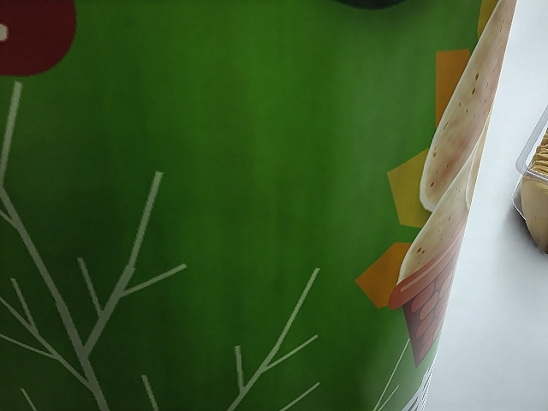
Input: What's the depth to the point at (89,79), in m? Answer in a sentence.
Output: Seen from the camera, the point at (89,79) lies at a depth of 0.029 m.
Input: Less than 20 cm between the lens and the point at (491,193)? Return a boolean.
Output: false
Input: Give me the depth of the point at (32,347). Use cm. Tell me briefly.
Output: The point at (32,347) sits 4.0 cm from the camera.
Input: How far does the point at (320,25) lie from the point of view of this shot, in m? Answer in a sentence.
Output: Seen from the camera, the point at (320,25) lies at a depth of 0.030 m.
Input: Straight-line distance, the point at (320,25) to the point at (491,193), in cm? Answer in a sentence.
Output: The direct distance between the point at (320,25) and the point at (491,193) works out to 25.2 cm.
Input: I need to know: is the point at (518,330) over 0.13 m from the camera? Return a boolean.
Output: true
